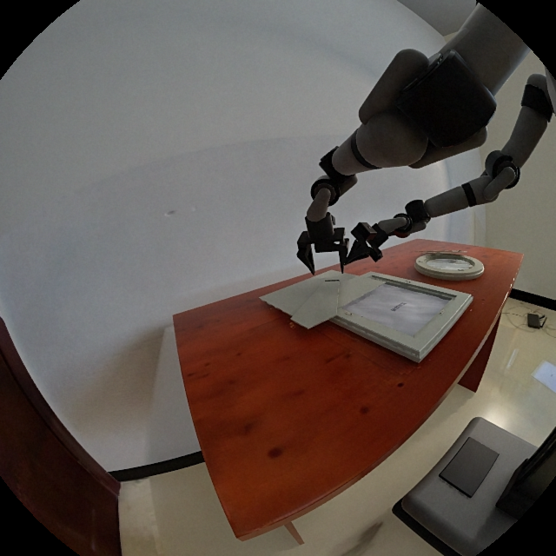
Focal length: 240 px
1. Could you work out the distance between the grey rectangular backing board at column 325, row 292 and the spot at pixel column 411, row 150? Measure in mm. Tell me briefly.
387 mm or so.
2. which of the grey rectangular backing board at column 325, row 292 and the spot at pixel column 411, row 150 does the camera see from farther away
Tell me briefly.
The grey rectangular backing board at column 325, row 292 is the more distant one.
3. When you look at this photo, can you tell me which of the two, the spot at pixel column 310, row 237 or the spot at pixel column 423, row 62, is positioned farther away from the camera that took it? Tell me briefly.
the spot at pixel column 310, row 237
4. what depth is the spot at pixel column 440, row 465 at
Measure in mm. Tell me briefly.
Around 455 mm.
